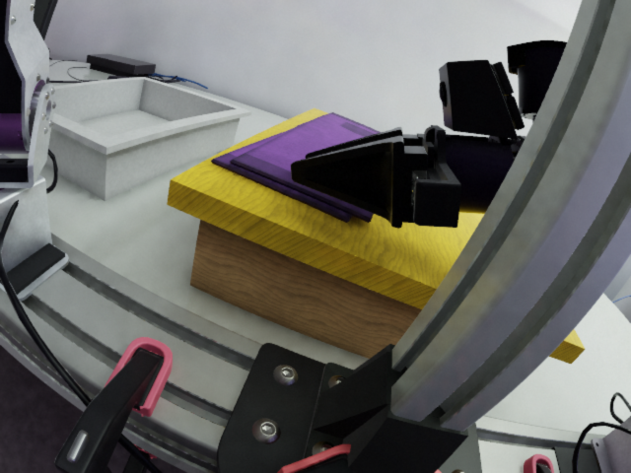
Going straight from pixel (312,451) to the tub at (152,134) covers 35.0 centimeters.
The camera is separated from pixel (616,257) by 7.1 centimeters.
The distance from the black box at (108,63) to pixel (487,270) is 119.1 centimeters.
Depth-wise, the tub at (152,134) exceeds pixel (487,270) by 23.7 centimeters.
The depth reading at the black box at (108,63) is 82.7 centimeters.
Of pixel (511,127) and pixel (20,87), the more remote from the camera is pixel (511,127).
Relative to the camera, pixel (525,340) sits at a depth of 9.3 centimeters.
